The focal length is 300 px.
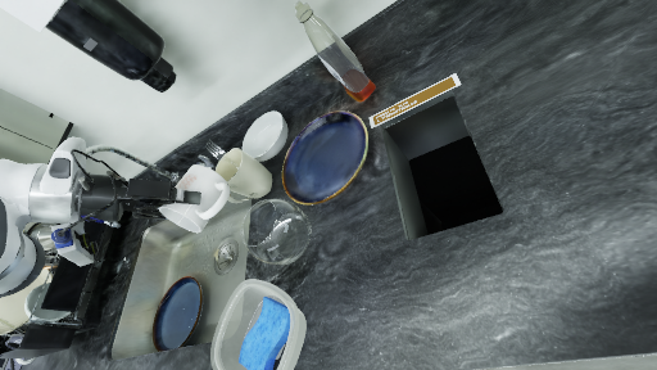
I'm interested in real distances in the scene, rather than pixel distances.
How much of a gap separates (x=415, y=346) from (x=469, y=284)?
0.362 ft

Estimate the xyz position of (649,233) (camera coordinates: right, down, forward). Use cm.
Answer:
(34.7, 5.2, 32.9)

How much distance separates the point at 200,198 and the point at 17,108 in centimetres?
57.3

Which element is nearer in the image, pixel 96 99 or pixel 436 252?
pixel 436 252

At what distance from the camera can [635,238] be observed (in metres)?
0.333

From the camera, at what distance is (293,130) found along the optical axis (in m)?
0.783

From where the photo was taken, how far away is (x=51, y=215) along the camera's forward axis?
17.21 inches

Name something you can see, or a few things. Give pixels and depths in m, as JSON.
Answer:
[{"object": "white bowl", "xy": [264, 135], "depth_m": 0.821}, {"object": "clear stemless drinking glass", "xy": [279, 222], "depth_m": 0.527}, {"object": "white mug", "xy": [194, 216], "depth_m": 0.511}, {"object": "dark blue plate", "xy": [309, 166], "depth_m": 0.673}, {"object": "clear soap bottle", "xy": [325, 35], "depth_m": 0.552}]

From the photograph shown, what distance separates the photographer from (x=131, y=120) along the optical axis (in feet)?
2.623

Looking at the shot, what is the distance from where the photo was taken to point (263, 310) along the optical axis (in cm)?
55.2

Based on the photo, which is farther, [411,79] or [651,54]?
[411,79]

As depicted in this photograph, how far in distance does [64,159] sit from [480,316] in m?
0.594

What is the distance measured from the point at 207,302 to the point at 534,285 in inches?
33.62

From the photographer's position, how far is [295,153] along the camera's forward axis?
0.713 m

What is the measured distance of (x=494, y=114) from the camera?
48.8cm

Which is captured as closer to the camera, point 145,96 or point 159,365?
point 159,365

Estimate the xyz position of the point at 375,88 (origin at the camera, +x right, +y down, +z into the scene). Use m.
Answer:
(0.103, -0.213, 0.668)

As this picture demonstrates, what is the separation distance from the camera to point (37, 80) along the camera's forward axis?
0.683 metres
